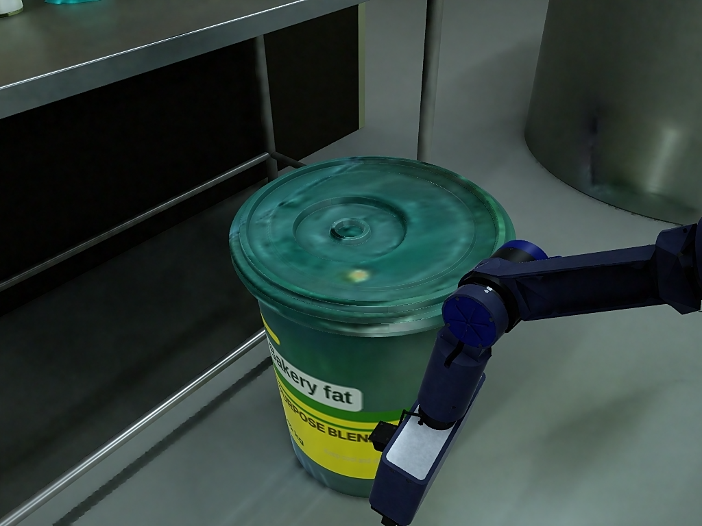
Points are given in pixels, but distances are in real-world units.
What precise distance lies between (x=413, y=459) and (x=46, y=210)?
1.370m

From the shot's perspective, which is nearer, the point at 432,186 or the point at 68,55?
the point at 68,55

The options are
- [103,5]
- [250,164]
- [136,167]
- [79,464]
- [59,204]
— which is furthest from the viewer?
[250,164]

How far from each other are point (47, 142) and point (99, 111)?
0.157 metres

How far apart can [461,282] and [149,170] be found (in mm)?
1448

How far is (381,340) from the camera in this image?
79.8 cm

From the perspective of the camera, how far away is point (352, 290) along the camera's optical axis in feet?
2.580

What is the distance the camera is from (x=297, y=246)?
86.0 centimetres

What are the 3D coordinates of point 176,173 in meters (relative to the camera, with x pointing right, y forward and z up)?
(-0.551, 1.788, 0.283)

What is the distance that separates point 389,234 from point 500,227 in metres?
0.172

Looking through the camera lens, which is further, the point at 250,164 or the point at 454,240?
the point at 250,164

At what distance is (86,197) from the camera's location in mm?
1585

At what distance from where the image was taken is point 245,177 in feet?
6.645

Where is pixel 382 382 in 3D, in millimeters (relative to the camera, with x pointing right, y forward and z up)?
(48, 864, -182)

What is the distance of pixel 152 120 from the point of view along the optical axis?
1.648 meters

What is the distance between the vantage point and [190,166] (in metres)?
1.818

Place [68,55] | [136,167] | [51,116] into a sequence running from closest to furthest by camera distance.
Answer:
[68,55] < [51,116] < [136,167]

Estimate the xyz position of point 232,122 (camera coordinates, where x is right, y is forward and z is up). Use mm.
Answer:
(-394, 1877, 465)

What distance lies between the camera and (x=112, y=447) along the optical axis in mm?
1059

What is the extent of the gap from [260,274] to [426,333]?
25.2 cm

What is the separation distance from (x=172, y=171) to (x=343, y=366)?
116.4 cm

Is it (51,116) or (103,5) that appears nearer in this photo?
(103,5)

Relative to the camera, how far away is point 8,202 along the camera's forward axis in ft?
4.687
